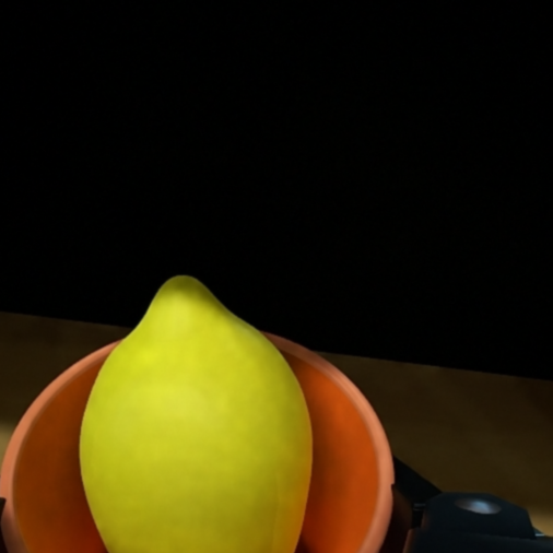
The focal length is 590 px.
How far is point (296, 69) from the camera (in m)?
0.161
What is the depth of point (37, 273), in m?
0.227
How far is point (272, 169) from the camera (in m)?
0.181
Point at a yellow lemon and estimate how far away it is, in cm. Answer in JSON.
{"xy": [191, 509], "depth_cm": 8.0}
